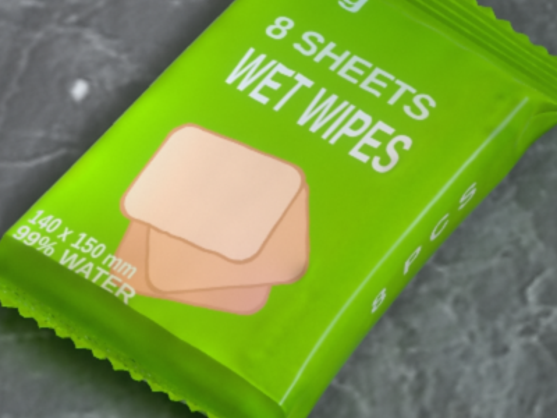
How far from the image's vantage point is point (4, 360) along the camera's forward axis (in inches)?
14.41

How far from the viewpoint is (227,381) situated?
13.80 inches

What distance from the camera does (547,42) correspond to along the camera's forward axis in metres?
0.401

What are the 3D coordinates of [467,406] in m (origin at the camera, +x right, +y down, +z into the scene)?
(0.025, 0.027, 0.362)

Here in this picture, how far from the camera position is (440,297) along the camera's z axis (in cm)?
37.3

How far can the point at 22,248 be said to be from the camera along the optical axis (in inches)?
14.24

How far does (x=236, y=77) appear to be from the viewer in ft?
1.237

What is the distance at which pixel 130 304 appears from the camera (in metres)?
0.355

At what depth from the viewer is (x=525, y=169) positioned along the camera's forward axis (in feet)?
1.267

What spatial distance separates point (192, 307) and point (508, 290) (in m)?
0.047

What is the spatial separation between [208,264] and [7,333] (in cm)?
3.1

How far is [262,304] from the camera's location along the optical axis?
35.5 cm

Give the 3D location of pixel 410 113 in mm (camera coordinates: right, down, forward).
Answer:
(18, -13, 374)

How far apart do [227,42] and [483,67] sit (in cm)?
3.6

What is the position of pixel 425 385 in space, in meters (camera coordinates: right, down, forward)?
(0.020, 0.024, 0.364)
